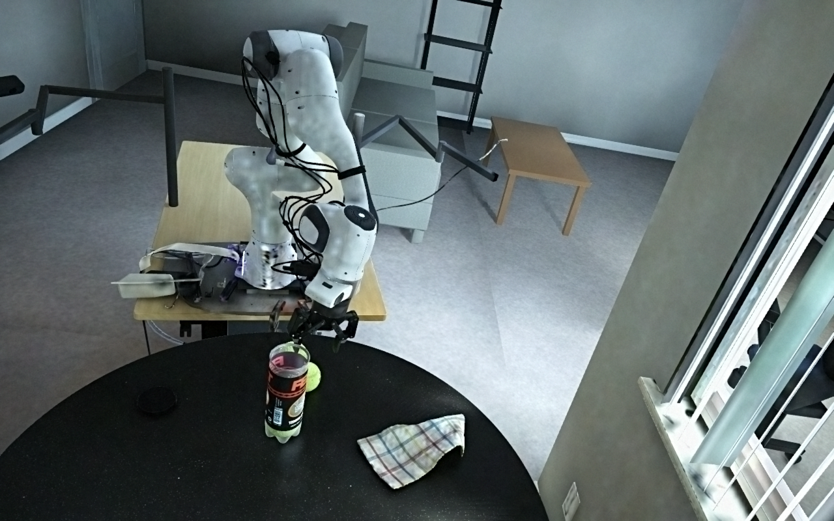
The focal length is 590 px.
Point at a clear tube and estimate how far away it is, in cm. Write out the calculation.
Location: (284, 420)
Edges: (267, 390), (304, 395)
Apparent span = sqrt((304 - 267)^2 + (395 - 390)^2) = 37 px
Actual span: about 7.4 cm
Depth = focal length * actual span / apparent span = 590 * 7.4 / 37 = 118.0 cm
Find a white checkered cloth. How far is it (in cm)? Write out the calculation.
Location: (406, 454)
Edges: (372, 466), (464, 428)
Apparent span = sqrt((464 - 372)^2 + (466 - 428)^2) = 100 px
Actual span: about 22.1 cm
Depth = focal length * actual span / apparent span = 590 * 22.1 / 100 = 130.4 cm
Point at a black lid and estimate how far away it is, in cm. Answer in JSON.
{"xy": [146, 403], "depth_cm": 123.9}
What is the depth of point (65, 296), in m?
2.622
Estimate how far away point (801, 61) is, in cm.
106.8
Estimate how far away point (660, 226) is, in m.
1.494
